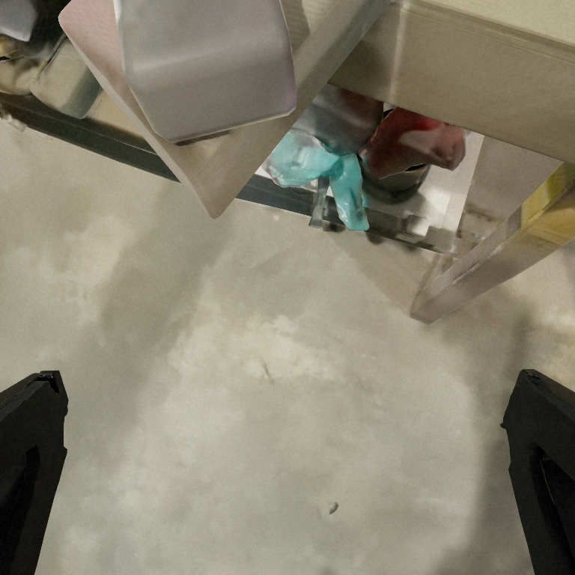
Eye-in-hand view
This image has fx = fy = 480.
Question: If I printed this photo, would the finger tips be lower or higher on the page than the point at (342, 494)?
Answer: Higher

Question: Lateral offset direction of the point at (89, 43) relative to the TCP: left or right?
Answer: Left

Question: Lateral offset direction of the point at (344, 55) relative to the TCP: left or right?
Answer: Right

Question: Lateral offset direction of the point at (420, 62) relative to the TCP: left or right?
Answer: Right

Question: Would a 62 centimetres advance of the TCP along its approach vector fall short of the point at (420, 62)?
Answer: No

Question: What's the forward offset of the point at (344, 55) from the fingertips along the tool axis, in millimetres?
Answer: 266 millimetres

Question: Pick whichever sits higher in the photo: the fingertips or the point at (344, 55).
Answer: The point at (344, 55)

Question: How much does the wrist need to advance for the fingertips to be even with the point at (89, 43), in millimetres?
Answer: 222 millimetres

